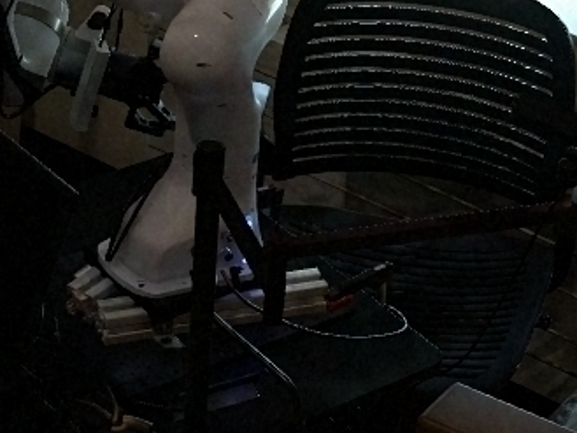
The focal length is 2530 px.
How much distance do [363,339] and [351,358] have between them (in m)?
0.053

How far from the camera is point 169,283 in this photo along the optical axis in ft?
10.779

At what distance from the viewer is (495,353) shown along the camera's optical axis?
12.453 ft

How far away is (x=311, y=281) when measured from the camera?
3.383m

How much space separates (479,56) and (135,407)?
39.81 inches

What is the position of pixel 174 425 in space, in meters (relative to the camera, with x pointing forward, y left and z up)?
(3.175, 0.143, -0.261)

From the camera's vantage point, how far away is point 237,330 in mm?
3332

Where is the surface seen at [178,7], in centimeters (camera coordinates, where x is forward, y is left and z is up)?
(322.5, 14.0, 26.5)

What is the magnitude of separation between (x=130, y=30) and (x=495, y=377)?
1.215m

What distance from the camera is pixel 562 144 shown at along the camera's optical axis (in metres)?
3.896

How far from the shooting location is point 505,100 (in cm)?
393.8

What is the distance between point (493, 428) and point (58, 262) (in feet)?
2.068

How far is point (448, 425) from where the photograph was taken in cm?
330.7

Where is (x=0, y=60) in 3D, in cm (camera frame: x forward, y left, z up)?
(352.1, 39.8, 21.6)

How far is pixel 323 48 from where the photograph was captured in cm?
392.3

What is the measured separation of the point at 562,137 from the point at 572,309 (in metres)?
1.390

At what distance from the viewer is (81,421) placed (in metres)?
3.139

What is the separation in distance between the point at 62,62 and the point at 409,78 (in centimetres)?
58.4
